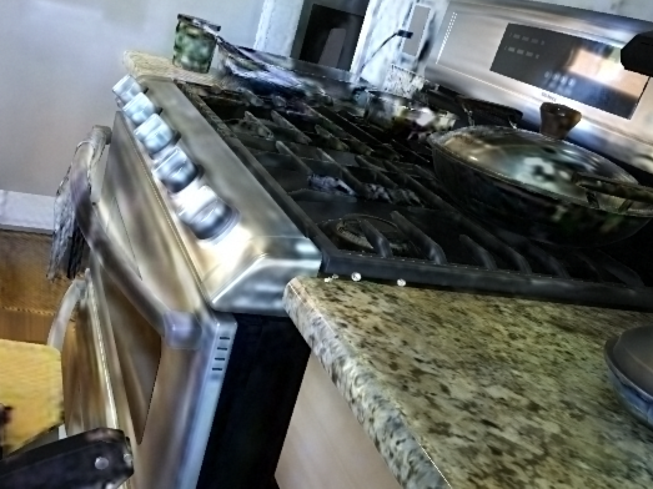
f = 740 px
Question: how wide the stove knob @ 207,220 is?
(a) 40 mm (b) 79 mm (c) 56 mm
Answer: (a)

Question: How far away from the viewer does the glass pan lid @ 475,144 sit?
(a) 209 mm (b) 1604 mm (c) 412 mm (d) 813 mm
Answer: (d)

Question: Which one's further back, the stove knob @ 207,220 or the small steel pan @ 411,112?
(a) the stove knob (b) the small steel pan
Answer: (b)

